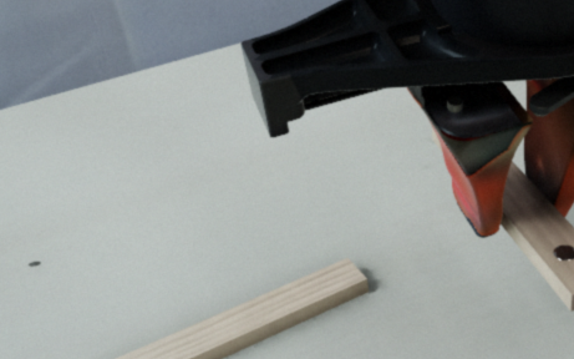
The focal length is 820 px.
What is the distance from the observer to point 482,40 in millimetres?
210

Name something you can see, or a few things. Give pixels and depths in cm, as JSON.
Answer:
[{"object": "plain light wooden stick", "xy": [300, 296], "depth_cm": 33.8}]

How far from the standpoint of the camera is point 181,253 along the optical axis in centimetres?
39.1

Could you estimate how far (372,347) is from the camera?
0.316 meters

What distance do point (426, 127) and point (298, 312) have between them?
16.3 centimetres

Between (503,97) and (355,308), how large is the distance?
0.446 ft

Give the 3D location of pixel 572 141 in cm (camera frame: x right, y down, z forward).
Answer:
(9.1, -1.2, 25.2)

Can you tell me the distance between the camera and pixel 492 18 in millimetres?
205

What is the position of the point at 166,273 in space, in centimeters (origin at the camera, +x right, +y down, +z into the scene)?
(-5.3, 4.2, 38.0)

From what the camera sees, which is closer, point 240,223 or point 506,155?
point 506,155

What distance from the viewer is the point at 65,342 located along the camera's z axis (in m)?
0.352

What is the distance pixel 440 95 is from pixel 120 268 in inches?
8.26

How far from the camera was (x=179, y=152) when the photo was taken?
0.474m

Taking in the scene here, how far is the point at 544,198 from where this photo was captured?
0.278 m

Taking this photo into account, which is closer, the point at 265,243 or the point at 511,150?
the point at 511,150

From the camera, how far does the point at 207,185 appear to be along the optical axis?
1.442ft

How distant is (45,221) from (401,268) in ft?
0.627
